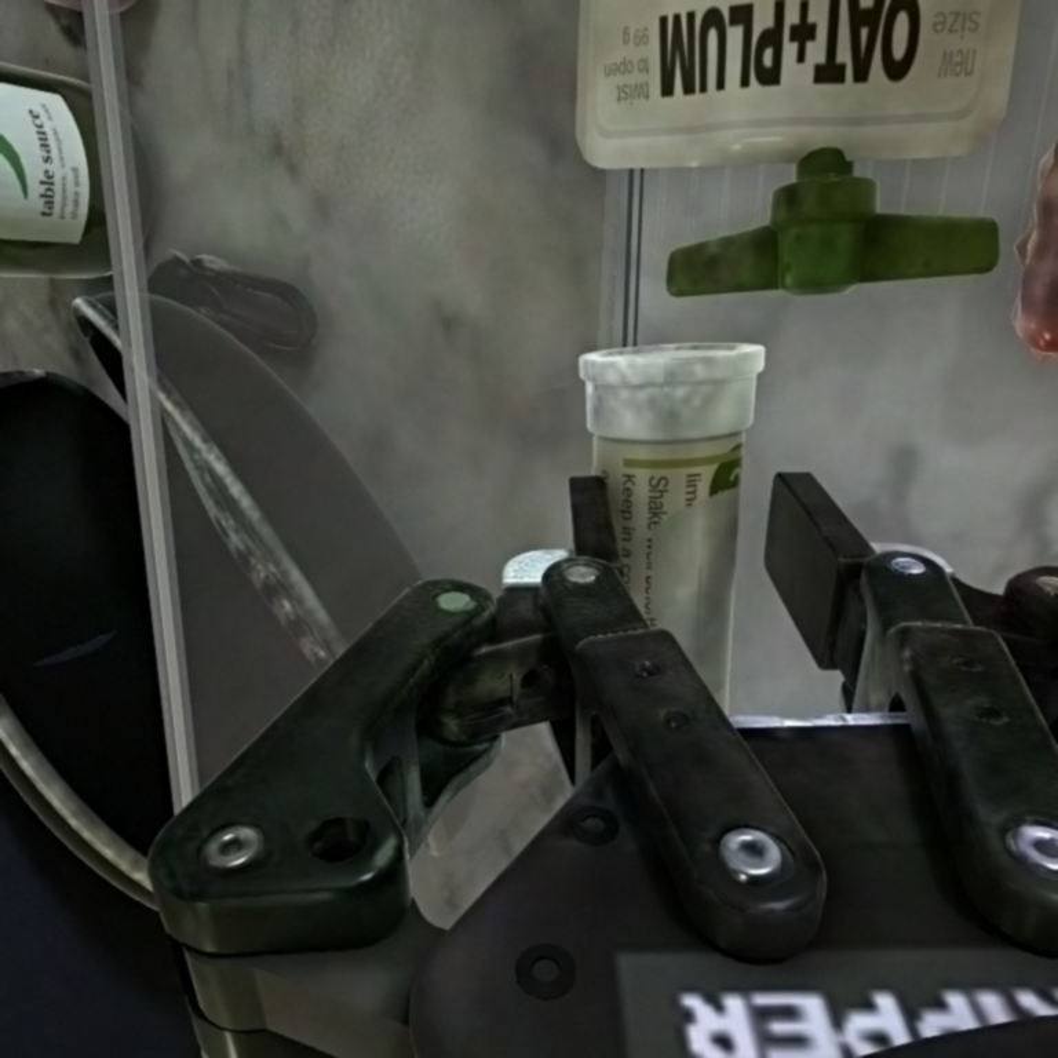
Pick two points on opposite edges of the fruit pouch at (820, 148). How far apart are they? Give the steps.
True size ~ 6.5 cm
Opposite edges: (585, 148), (977, 148)
Size in pixels = 977 - 585 = 392 px
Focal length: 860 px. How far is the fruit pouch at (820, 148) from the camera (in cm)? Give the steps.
Distance from the camera = focal length * true size / size in pixels = 860 * 6.5 / 392 = 14.3 cm
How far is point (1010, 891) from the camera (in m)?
0.071
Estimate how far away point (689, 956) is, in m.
0.072
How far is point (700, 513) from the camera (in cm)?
15.7
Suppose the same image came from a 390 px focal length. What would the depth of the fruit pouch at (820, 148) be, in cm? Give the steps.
Distance from the camera = focal length * true size / size in pixels = 390 * 6.5 / 392 = 6.5 cm
